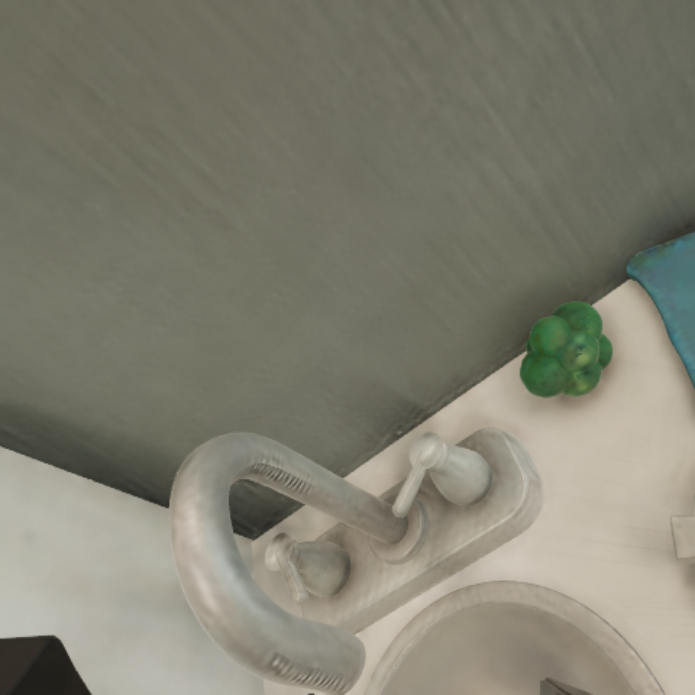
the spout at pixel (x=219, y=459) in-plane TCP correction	7 cm left and 2 cm up
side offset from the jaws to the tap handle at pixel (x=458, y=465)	2 cm right
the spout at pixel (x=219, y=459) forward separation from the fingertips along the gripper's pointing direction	8 cm
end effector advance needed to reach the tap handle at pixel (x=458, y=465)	14 cm
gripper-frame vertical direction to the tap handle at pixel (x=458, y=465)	down
